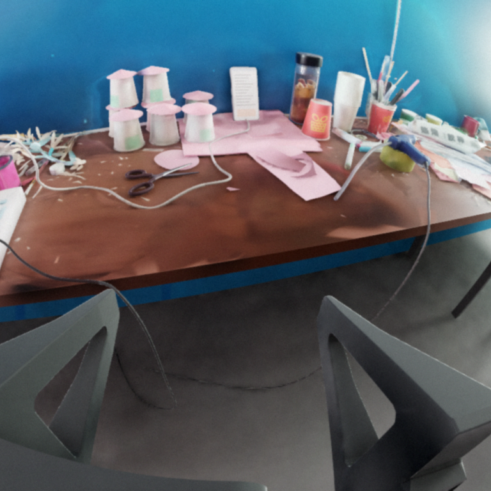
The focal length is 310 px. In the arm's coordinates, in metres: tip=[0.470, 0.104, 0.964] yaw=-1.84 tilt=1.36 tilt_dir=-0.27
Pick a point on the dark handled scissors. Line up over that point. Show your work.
Dark handled scissors: pixel (138, 193)
Going straight down, the gripper lands at: (208, 476)
Error right in the image ~ -0.133 m
Error up in the image ~ 0.342 m
Image right, in the arm's axes = (cos(yaw), sin(yaw)) = (cos(-1.84), sin(-1.84)) = (-0.266, -0.964)
Image up, in the arm's axes = (-sin(yaw), cos(yaw)) = (0.964, -0.266)
Move = error right * image right + error up * image up = -0.133 * (-0.266, -0.964) + 0.342 * (0.964, -0.266) = (0.365, 0.037) m
New position = tip + move = (0.470, 0.104) + (0.365, 0.037) = (0.835, 0.141) m
Length of the move = sqrt(0.365**2 + 0.037**2) = 0.367 m
Lined up before the move (within 0.02 m)? 0.367 >= 0.02, so no
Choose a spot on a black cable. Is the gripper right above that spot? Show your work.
Black cable: pixel (30, 266)
Going straight down, the gripper lands at: (208, 476)
Error right in the image ~ -0.239 m
Error up in the image ~ 0.158 m
Image right, in the arm's axes = (cos(yaw), sin(yaw)) = (cos(-1.84), sin(-1.84)) = (-0.266, -0.964)
Image up, in the arm's axes = (-sin(yaw), cos(yaw)) = (0.964, -0.266)
Move = error right * image right + error up * image up = -0.239 * (-0.266, -0.964) + 0.158 * (0.964, -0.266) = (0.216, 0.188) m
New position = tip + move = (0.470, 0.104) + (0.216, 0.188) = (0.686, 0.292) m
Length of the move = sqrt(0.216**2 + 0.188**2) = 0.286 m
Lined up (within 0.02 m)? 0.286 >= 0.02, so no
